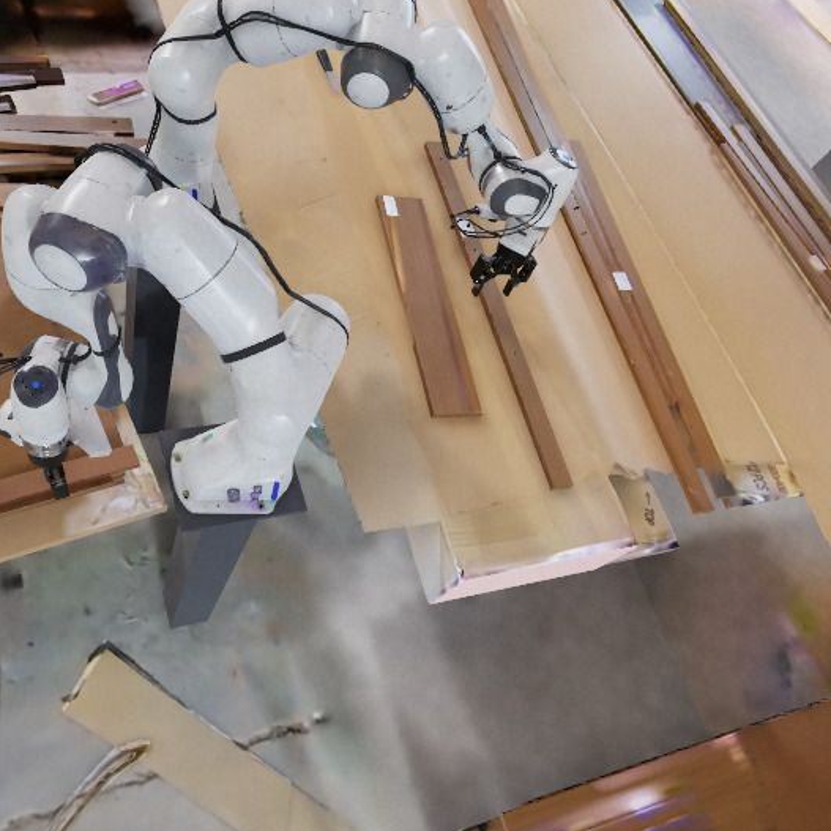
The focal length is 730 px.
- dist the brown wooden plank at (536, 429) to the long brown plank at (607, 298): 0.70 metres
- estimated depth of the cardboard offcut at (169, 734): 2.03 metres
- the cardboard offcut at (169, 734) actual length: 0.68 metres
